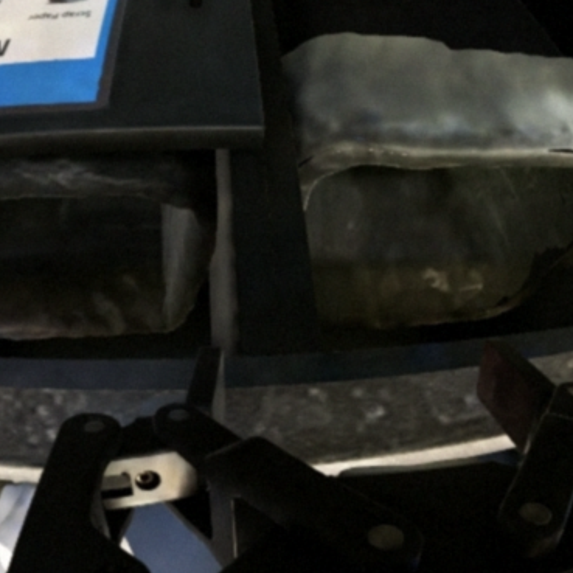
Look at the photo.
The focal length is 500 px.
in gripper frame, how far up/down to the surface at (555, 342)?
down: 3.7cm
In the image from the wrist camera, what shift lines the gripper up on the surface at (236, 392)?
left: 4.0cm, down: 2.5cm
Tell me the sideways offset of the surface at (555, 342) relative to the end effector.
right: 14.0cm
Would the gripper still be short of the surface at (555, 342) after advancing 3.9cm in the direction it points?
yes
